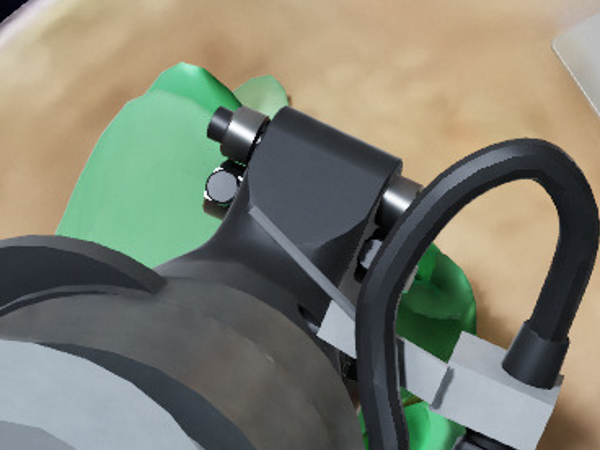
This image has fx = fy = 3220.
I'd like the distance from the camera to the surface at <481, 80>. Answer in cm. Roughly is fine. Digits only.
77
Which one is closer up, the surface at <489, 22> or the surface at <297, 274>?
surface at <297, 274>
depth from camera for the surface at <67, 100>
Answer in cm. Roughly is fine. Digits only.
77
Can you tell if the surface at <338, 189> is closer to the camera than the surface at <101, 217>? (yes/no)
yes
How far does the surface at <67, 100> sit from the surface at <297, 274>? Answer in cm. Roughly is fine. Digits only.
21
